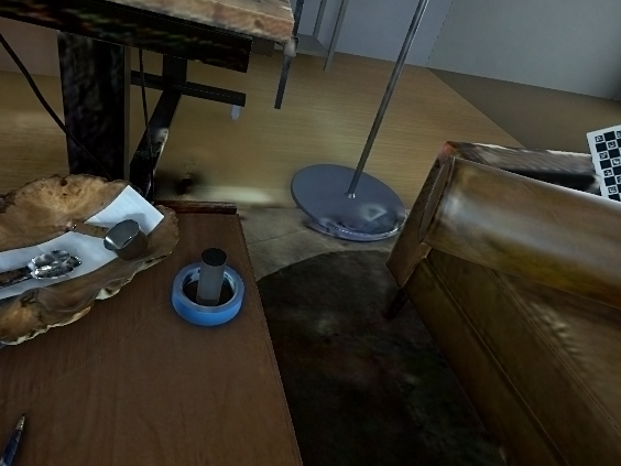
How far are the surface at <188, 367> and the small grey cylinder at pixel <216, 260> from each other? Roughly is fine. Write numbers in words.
Thirteen centimetres.
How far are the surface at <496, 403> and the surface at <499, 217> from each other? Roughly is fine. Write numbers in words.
Thirty-six centimetres.
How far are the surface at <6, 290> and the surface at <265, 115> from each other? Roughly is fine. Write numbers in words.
One hundred seventy-three centimetres.
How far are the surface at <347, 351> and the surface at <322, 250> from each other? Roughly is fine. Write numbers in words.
Thirty-eight centimetres.
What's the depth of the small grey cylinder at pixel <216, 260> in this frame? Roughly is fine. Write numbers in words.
Fifty-three centimetres.
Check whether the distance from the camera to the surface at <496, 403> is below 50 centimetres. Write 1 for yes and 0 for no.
0
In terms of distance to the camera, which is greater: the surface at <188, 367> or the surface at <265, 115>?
The surface at <265, 115>.
